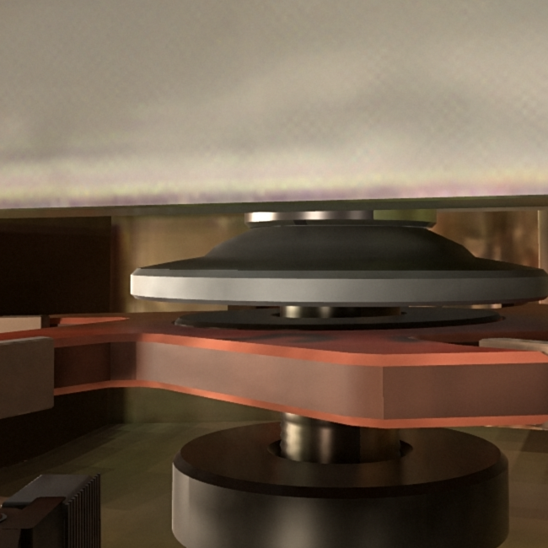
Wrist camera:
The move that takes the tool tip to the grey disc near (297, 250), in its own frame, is 0.6 cm to the left, 4.2 cm up and 2.0 cm forward.
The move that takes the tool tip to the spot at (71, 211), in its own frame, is 4.5 cm to the left, 4.9 cm up and 1.3 cm forward.
